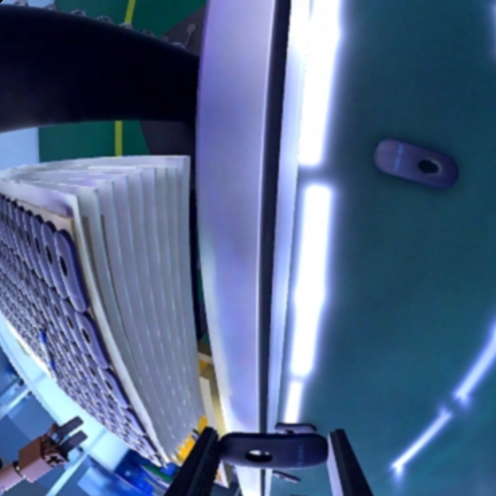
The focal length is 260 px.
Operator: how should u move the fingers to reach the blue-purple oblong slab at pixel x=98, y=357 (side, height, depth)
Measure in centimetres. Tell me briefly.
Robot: Estimate: 13.2 centimeters left, 2.0 centimeters up and 3.9 centimeters forward.
